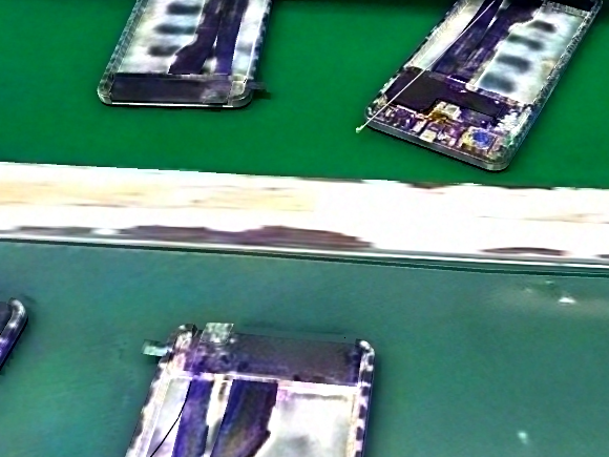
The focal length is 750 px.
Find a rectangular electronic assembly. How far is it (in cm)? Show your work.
Position in the image: (193, 27)
Edge pixels: (131, 14), (267, 32)
Size in pixels = √((267 - 131)² + (32 - 14)²) = 137 px
Real size ≈ 7.8 cm
Depth = focal length × real size / size in pixels = 750 × 7.8 / 137 = 42.7 cm
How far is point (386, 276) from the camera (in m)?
0.304
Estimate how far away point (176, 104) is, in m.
0.371
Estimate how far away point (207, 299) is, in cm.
29.3
